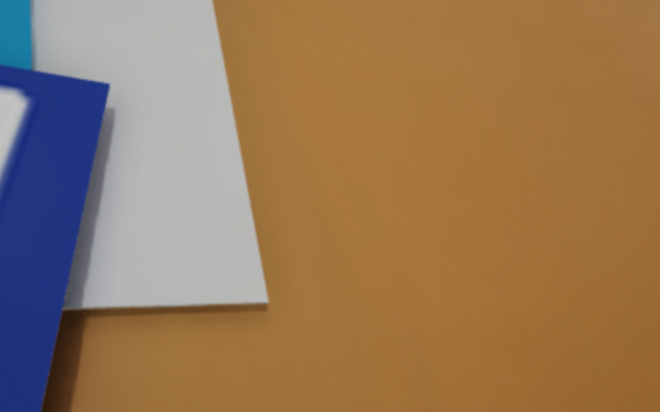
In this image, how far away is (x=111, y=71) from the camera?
72mm

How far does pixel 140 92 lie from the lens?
7.2 centimetres

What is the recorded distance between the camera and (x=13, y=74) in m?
0.06

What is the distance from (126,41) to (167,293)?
1.81 inches

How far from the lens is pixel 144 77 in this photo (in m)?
0.07

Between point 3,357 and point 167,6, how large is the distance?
6.9cm

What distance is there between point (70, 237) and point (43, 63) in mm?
35

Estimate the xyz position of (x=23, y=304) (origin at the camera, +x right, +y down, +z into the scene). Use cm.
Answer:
(-2.8, 0.9, 4.3)

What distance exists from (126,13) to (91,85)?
0.086ft

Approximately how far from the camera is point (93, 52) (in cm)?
7.3

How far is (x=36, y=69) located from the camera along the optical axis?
0.218ft

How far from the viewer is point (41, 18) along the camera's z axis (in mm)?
73

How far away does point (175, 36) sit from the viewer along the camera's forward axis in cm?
8.3

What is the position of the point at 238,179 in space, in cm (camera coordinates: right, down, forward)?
(-1.4, -0.4, 6.9)

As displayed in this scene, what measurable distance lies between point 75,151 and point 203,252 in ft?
0.06

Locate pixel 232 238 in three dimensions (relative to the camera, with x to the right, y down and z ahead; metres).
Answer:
(-0.013, 0.004, 0.063)

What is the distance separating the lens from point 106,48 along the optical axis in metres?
0.07
